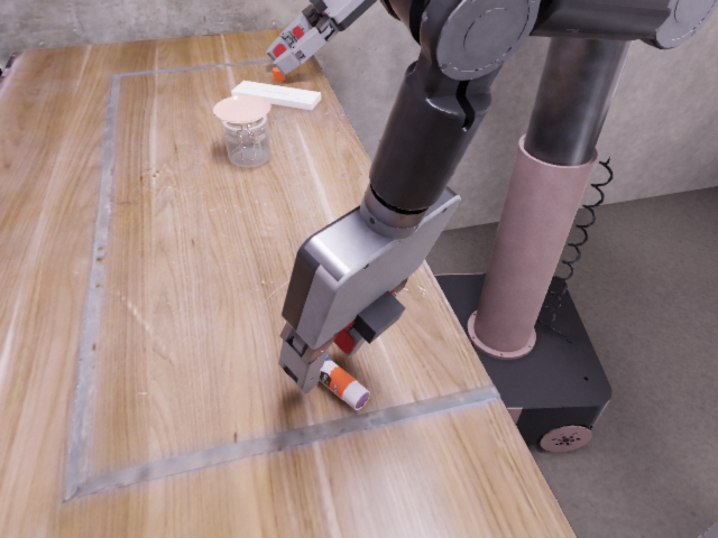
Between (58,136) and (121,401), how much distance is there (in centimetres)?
68.3

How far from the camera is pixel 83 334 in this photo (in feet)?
2.17

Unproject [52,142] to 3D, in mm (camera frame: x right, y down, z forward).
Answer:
(-596, -245, 1006)

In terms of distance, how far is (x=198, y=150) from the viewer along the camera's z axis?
99.1 cm

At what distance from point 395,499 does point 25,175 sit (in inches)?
33.47

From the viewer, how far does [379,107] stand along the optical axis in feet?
5.68

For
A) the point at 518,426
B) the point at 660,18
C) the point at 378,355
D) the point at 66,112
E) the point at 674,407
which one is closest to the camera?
the point at 660,18

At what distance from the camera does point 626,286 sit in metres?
1.97

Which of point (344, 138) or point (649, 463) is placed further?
point (649, 463)

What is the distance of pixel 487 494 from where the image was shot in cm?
51.7

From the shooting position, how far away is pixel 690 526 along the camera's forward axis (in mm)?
1332

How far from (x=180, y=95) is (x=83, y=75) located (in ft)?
0.90

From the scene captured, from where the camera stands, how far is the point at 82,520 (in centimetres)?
49.5

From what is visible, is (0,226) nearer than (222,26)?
Yes

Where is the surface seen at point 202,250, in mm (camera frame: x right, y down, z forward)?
(-236, -28, 781)

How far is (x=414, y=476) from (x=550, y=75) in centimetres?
75.8

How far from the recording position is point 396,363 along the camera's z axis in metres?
0.63
